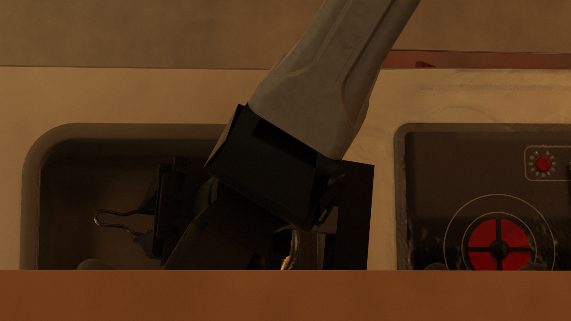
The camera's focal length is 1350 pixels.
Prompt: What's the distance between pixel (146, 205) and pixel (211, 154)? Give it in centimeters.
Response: 19.7 centimetres.

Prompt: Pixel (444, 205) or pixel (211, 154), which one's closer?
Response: Pixel (211, 154).

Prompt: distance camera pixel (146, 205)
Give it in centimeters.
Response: 104.2 centimetres.

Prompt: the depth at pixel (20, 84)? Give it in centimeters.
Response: 107.6 centimetres.

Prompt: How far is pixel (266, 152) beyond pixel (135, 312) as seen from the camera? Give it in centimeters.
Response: 18.9 centimetres.

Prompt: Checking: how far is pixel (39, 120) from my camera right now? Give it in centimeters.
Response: 107.2 centimetres.

